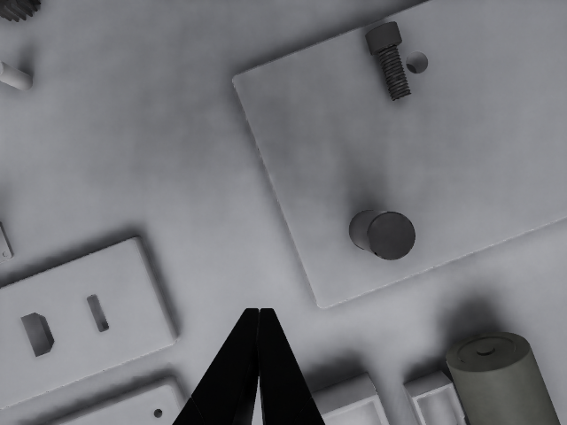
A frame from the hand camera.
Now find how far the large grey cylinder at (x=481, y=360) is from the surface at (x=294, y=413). 109 mm
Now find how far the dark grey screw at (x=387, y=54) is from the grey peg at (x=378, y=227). 72 mm
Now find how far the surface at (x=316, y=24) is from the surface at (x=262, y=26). 24 mm
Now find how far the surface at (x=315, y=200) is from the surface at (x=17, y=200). 136 mm
